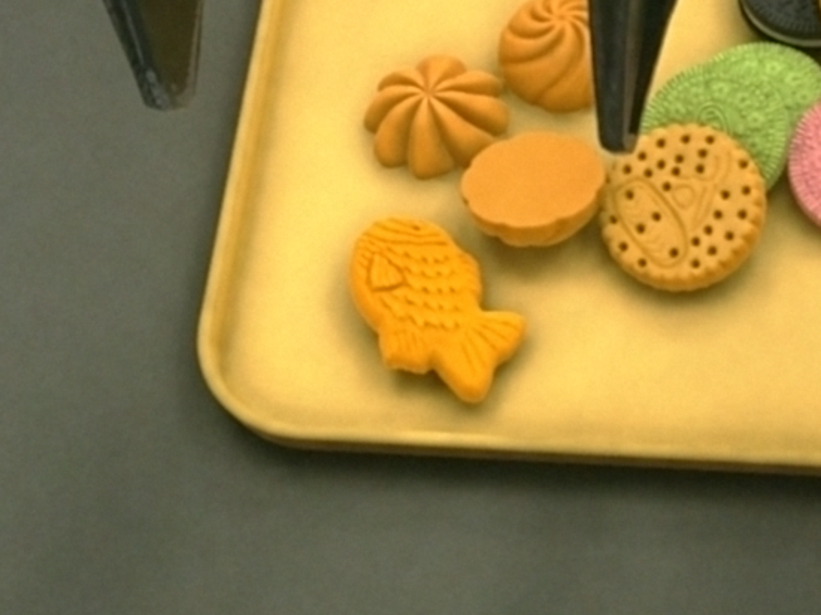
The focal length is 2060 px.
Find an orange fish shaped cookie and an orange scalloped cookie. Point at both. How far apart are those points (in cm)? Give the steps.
Orange fish shaped cookie: pixel (393, 263), depth ≈ 59.1 cm
Orange scalloped cookie: pixel (456, 111), depth ≈ 62.1 cm
Gap in the image plane ≈ 5.1 cm
Depth gap = 62.1 - 59.1 = 3.0 cm
Distance = √(gap in the image plane² + depth gap²) = √(5.1² + 3.0²) = 5.9 cm
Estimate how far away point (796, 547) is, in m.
0.567
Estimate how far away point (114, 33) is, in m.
0.663
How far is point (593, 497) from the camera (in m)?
0.578
